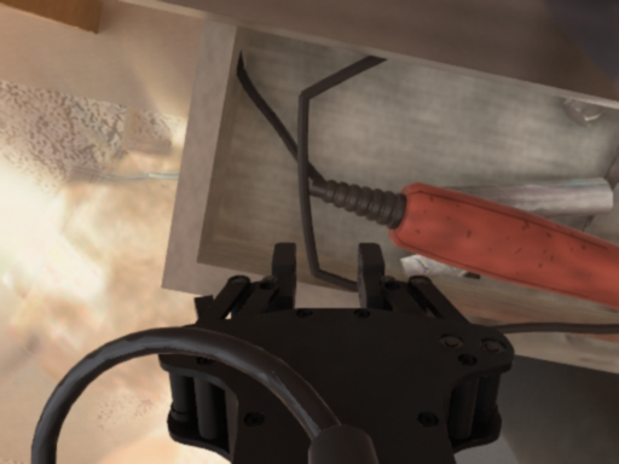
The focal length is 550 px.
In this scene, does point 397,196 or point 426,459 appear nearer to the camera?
point 426,459

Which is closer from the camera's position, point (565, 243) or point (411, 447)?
point (411, 447)

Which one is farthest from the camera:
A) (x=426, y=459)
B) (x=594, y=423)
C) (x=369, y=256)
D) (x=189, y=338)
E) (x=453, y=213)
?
(x=594, y=423)

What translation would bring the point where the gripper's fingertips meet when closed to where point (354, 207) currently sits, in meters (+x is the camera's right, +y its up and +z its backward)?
(0.012, 0.024, -0.021)

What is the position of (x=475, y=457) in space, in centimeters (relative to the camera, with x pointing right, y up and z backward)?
(24.1, -32.6, -79.3)

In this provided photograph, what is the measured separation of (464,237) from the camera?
223 millimetres

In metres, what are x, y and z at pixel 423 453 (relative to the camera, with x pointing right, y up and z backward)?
(0.022, -0.043, -0.107)

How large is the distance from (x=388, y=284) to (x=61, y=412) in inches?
4.64

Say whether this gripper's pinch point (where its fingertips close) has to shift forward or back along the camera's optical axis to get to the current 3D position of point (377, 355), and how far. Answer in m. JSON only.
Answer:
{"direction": "back", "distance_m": 0.071}

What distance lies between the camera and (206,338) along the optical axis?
0.220ft

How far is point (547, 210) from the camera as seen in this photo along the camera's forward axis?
0.26m

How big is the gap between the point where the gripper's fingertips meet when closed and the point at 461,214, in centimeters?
6.1

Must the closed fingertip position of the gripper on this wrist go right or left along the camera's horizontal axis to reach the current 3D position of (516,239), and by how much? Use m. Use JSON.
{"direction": "right", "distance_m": 0.079}

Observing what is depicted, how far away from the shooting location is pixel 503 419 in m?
0.67

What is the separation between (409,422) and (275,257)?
90 mm

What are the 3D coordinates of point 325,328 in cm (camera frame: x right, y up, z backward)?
(0.4, -2.6, -14.7)

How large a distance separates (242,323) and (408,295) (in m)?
0.05

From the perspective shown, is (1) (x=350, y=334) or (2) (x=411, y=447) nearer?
(2) (x=411, y=447)

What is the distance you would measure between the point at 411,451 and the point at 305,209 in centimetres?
13.1

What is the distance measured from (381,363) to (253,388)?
0.03 m

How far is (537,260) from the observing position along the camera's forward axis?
227 mm

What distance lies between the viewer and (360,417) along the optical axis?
0.12 metres

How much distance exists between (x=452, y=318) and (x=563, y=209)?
130mm

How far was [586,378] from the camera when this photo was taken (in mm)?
606

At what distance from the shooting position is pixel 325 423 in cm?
5.6

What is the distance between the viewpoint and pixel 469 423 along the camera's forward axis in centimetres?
14.0

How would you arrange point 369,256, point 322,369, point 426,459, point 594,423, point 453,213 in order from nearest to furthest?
point 426,459 → point 322,369 → point 369,256 → point 453,213 → point 594,423
